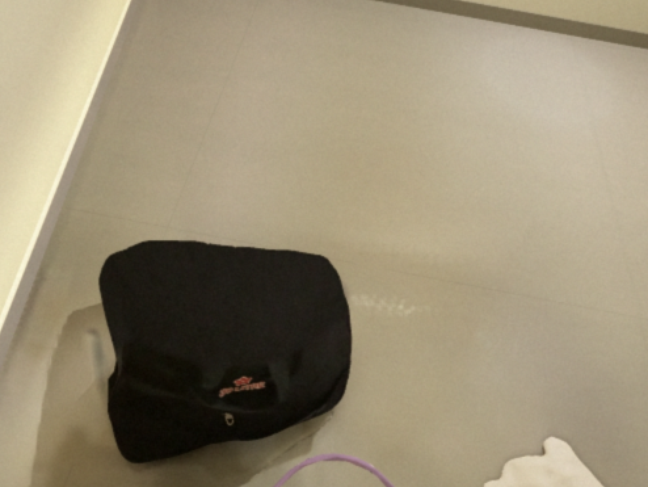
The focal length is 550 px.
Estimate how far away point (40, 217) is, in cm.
126.8
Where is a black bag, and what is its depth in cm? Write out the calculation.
Pixel: (192, 302)
Edges: (115, 353), (351, 337)
Size in pixels = √((351 - 115)² + (353 - 337)²) = 237 px
Real size ≈ 42.2 cm
Distance = focal length · real size / size in pixels = 550 · 42.2 / 237 = 97.9 cm
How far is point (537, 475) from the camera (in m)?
1.098
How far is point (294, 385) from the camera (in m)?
0.964
